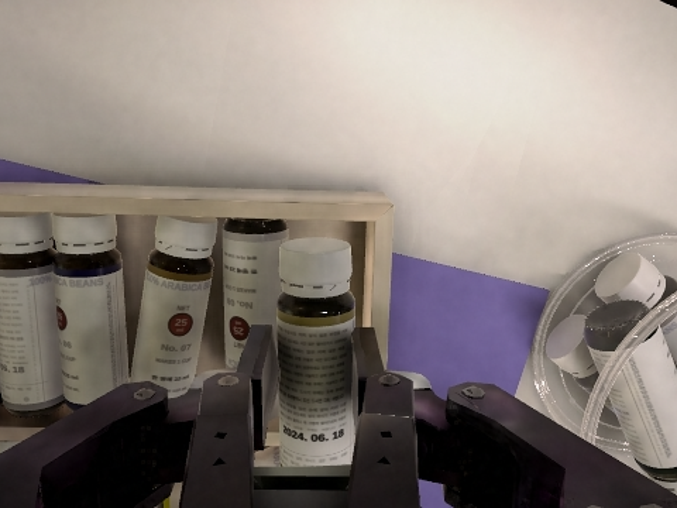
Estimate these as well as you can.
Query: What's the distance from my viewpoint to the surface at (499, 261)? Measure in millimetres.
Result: roughly 246 mm
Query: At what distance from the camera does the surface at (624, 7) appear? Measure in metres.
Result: roughly 0.223 m
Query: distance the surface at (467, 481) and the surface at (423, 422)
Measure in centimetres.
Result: roughly 1.7 cm
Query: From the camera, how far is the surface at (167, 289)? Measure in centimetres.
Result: roughly 21.8 cm
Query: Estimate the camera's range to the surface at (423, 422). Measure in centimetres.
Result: roughly 14.0 cm
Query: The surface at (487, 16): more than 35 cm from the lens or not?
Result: no
